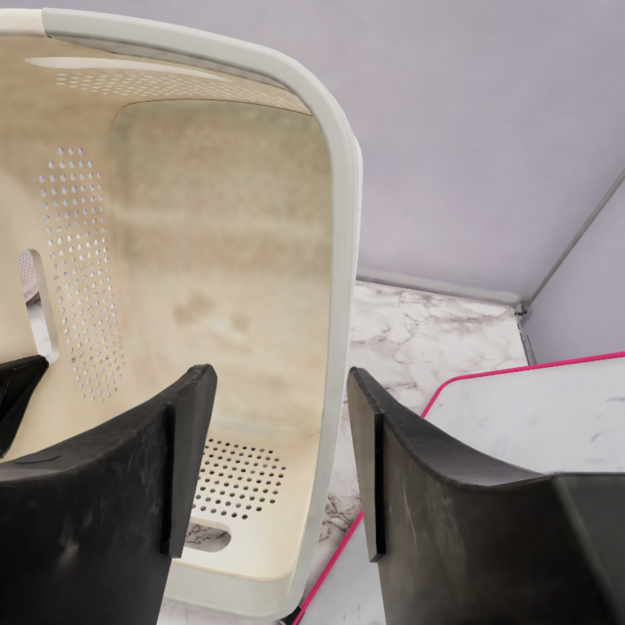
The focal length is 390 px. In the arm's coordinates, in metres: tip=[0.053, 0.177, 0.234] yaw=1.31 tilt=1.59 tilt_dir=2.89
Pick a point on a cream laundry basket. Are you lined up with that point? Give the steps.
Cream laundry basket: at (162, 115)
Spot straight below the gripper: (270, 536)
Gap right in the image ≈ -0.121 m
Gap up in the image ≈ 0.286 m
Image right, in the arm's axes = (cos(yaw), sin(yaw)) = (cos(1.31), sin(1.31)) = (0.258, 0.966)
Image up, in the arm's axes = (-sin(yaw), cos(yaw)) = (-0.966, 0.258)
Move = gap right × image right + gap up × image up = -0.121 × (0.258, 0.966) + 0.286 × (-0.966, 0.258) = (-0.307, -0.043) m
New position = tip + move = (0.053, 0.177) + (-0.307, -0.043) = (-0.254, 0.134) m
Distance to move = √((-0.307)² + (-0.043)²) = 0.310 m
Lined up (within 0.02 m)? 0.310 ≥ 0.02, so no
